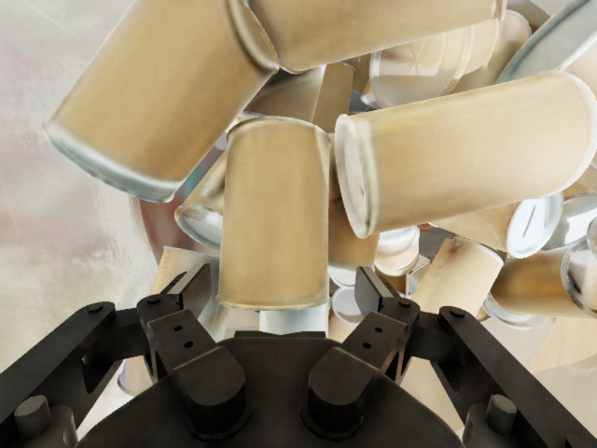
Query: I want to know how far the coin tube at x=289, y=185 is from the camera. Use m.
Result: 0.125 m
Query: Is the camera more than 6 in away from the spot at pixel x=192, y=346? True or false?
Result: false
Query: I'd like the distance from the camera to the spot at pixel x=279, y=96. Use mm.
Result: 158 mm
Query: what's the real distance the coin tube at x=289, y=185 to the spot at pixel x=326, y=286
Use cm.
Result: 6.0 cm
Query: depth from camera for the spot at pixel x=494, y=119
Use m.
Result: 0.102 m
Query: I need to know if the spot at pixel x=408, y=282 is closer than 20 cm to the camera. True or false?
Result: false
